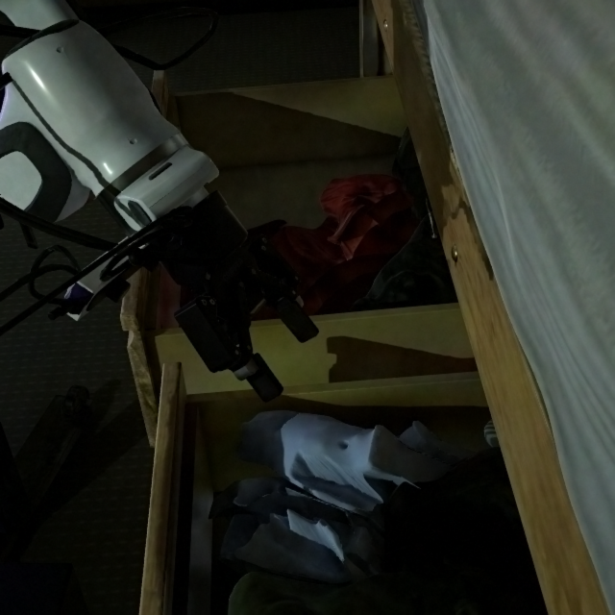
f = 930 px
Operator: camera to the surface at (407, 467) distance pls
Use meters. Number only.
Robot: 0.833
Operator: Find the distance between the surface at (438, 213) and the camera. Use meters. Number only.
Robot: 0.885
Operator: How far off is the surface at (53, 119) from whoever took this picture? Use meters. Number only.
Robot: 0.729
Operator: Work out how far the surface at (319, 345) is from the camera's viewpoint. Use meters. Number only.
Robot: 1.033
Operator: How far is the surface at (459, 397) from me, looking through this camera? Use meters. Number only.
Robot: 0.939
